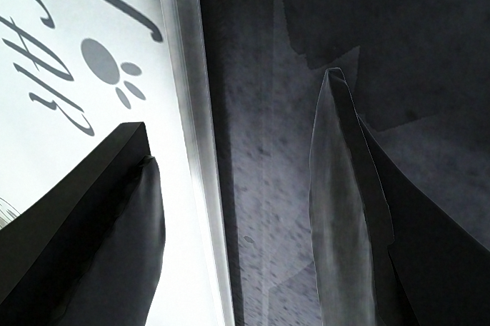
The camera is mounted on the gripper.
Is pixel (310, 265) still farther away than 0.9 centimetres along the line the tool tip is pointing?
Yes.
How much more forward travel do the fingers need to be level with pixel (53, 140)? Report lengths in centimetres. Say it as you would aloud.
Seven centimetres.
How far the fingers are from pixel (241, 15)? Report lengths in centimetres. Say it as you would aloud.
Three centimetres.
Which way is pixel (310, 265) from the fingertips, left or right, and how far? Report lengths in centimetres. Say it as you would aloud.
Right by two centimetres.
